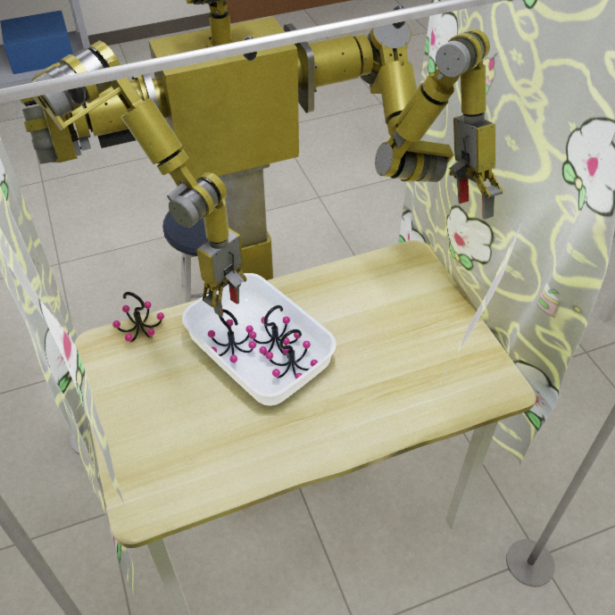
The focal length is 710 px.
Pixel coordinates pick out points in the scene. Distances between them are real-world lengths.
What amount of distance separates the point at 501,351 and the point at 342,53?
2.681ft

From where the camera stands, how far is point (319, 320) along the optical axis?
184.7cm

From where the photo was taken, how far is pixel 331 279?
1.943 meters

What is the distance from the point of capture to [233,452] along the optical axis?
1.595 metres

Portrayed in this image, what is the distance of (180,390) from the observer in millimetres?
1705

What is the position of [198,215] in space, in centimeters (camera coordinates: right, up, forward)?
(-20.6, 17.4, 133.5)

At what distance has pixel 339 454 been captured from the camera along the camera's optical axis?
1.593m

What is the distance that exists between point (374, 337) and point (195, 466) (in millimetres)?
552

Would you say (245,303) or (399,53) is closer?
(399,53)

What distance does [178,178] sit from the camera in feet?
4.399

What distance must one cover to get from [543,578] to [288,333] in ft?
3.810

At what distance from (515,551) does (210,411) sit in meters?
1.123

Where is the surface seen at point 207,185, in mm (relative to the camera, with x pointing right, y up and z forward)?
(-192, 234, 1350)

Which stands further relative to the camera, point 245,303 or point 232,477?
point 245,303

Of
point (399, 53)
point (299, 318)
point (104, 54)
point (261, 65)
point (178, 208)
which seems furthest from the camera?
point (299, 318)

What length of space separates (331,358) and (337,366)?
0.029 meters

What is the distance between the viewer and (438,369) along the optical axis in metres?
1.745

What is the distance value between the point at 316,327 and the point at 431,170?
18.43 inches

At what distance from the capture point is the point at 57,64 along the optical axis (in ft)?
4.304

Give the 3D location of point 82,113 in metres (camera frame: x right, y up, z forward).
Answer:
(-0.395, 0.340, 1.230)

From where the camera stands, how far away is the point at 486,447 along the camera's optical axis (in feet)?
6.227

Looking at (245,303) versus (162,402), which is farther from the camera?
(245,303)

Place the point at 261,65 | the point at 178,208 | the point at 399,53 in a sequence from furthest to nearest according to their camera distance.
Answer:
the point at 399,53 > the point at 261,65 > the point at 178,208
